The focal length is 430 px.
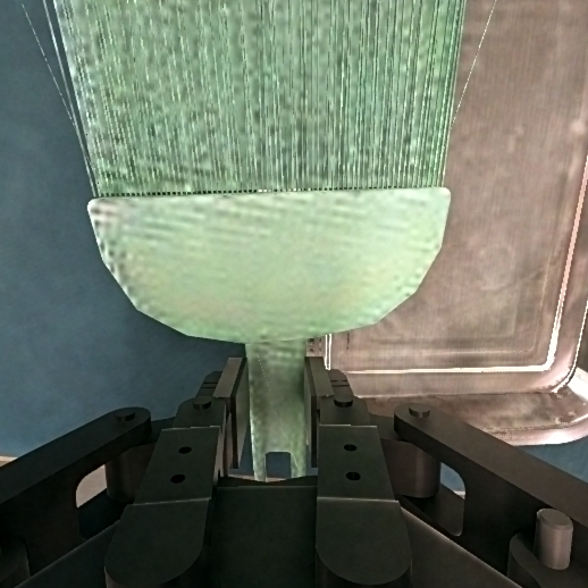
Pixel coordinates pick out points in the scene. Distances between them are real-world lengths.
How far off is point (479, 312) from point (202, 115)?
0.162 meters

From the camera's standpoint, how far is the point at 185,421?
10.3cm

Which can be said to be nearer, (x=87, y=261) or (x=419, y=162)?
(x=419, y=162)

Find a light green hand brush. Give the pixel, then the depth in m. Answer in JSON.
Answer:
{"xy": [299, 122], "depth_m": 0.132}

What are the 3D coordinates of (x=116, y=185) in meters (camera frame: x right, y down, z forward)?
(-0.056, -0.034, 0.134)

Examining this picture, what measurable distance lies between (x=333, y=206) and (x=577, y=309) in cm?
15.8

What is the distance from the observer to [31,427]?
0.223m

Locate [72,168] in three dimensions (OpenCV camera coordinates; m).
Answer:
(-0.099, -0.056, 0.187)

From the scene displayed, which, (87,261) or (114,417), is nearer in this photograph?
(114,417)

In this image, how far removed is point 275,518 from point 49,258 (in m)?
0.177

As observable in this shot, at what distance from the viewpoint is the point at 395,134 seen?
134 millimetres

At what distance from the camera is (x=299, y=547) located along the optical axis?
65 mm

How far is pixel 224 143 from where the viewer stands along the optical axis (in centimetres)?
13.3

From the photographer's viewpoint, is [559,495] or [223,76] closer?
[559,495]

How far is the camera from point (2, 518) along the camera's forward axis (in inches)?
2.92

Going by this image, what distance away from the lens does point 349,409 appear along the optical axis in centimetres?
10.9

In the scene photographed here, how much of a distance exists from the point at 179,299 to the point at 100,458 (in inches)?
2.40

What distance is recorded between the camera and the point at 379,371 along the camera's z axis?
222 mm
